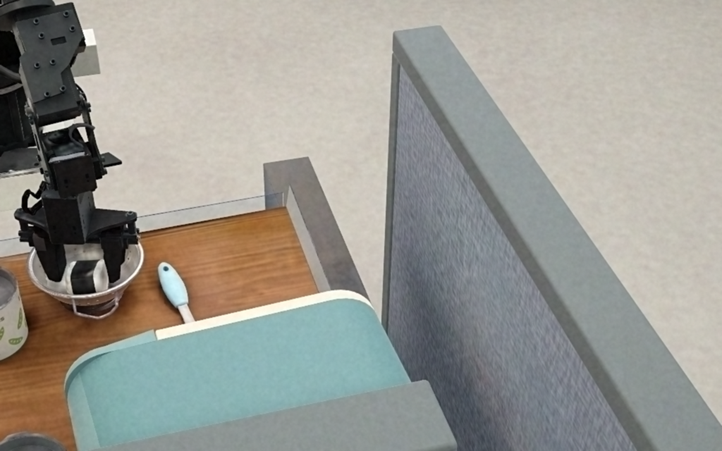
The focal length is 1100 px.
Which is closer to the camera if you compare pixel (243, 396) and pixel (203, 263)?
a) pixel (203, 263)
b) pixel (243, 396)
b
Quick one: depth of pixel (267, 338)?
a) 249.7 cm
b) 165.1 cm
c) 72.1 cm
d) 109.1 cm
c
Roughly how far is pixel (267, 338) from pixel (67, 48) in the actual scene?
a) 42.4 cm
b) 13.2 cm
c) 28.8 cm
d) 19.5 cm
c
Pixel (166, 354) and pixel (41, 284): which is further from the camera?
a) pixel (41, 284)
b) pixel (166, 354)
a
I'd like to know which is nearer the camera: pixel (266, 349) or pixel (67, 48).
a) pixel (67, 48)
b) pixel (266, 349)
b
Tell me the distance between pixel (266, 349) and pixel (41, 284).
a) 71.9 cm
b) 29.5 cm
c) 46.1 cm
b
